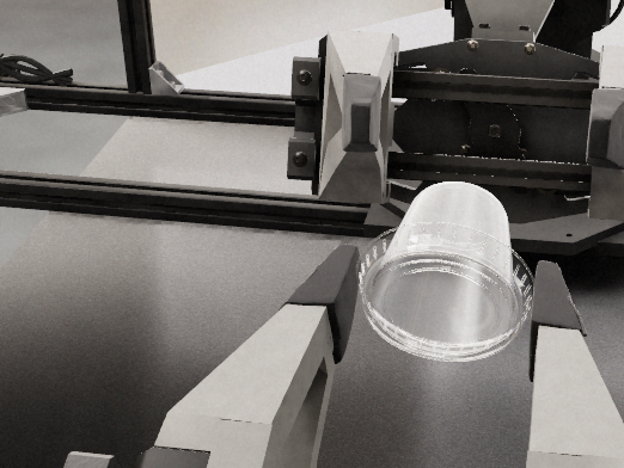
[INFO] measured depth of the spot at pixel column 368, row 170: 17 inches
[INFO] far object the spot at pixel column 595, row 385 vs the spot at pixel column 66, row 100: the spot at pixel column 66, row 100
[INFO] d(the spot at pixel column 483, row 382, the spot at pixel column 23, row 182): 15 inches
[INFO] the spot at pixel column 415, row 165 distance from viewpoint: 18 inches
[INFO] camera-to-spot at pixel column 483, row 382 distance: 27 inches
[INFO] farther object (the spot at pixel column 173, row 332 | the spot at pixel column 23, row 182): the spot at pixel column 23, row 182
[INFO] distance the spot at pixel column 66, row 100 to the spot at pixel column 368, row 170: 25 inches
